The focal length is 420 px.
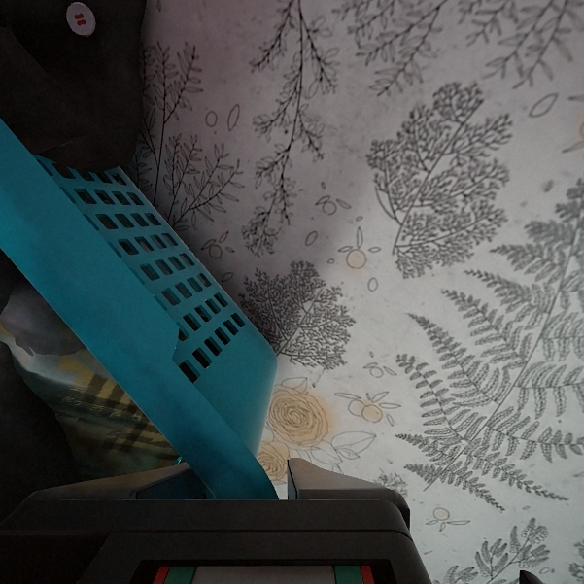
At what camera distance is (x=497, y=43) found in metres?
0.14

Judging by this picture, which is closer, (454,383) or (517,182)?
(517,182)

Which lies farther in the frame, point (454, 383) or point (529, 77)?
point (454, 383)

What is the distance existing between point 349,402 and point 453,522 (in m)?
0.08

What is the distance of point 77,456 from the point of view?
18.0 cm

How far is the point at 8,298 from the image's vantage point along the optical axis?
0.13m

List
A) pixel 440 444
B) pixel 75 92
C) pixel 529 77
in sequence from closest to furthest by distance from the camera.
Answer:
pixel 529 77
pixel 75 92
pixel 440 444

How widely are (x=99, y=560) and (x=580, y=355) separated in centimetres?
18.1

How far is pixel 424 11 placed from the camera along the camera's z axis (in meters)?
0.15

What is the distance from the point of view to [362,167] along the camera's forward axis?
17.4 cm

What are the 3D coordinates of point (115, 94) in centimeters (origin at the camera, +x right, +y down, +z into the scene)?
(-7.5, -8.4, 18.0)

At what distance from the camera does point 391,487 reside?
225 mm

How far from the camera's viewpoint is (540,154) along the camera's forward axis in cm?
15.1

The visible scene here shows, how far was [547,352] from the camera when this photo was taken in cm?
17.3

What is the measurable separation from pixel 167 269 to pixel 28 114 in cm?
7.5

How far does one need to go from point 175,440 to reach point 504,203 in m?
0.14

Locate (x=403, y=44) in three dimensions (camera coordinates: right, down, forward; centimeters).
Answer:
(4.1, -9.1, 15.4)
